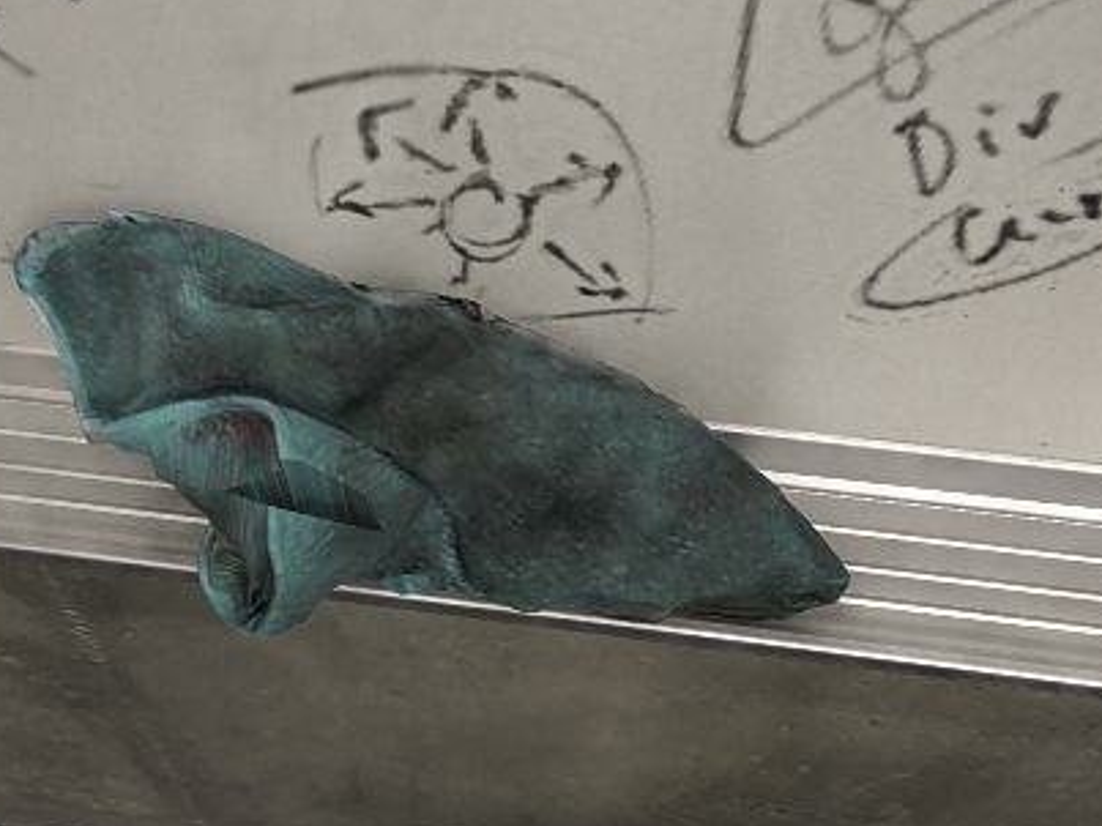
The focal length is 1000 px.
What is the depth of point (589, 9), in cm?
23.4
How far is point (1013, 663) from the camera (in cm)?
30.8
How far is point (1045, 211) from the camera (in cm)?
26.0
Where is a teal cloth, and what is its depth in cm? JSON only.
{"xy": [181, 326], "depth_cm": 28.4}
